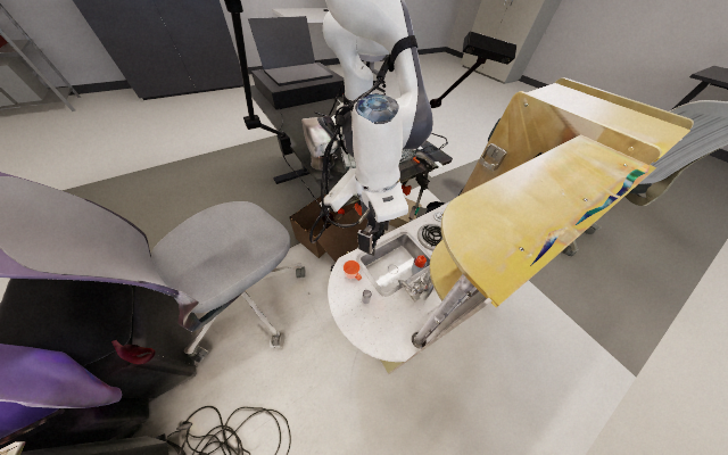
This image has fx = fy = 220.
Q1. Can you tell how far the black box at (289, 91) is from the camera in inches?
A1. 46 inches.

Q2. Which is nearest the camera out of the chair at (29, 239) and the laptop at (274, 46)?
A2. The chair.

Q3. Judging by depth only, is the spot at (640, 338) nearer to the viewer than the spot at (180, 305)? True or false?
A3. False.

